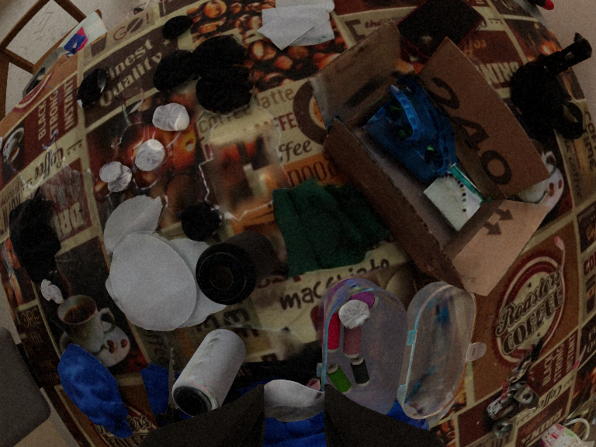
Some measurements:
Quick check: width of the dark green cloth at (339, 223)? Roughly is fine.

That'd be about 0.09 m.

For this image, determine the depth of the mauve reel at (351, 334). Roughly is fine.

It's about 0.25 m away.

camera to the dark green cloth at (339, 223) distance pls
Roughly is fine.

0.26 m from the camera.

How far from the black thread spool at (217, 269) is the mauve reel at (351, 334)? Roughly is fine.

It comes to 0.14 m.

